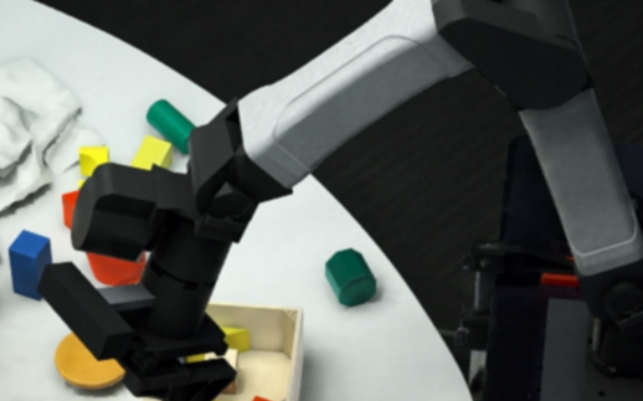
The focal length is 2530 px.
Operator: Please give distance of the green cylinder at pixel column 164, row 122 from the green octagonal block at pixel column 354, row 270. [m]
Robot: 0.29 metres.
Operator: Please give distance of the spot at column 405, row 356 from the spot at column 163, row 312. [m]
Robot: 0.45 metres.
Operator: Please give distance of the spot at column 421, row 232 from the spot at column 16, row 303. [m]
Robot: 1.15 metres.
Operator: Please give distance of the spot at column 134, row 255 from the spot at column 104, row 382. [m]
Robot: 0.41 metres.
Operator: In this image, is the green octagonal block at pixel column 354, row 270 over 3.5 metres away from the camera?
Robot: Nope.
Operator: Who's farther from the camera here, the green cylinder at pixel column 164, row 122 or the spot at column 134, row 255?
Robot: The green cylinder at pixel column 164, row 122.
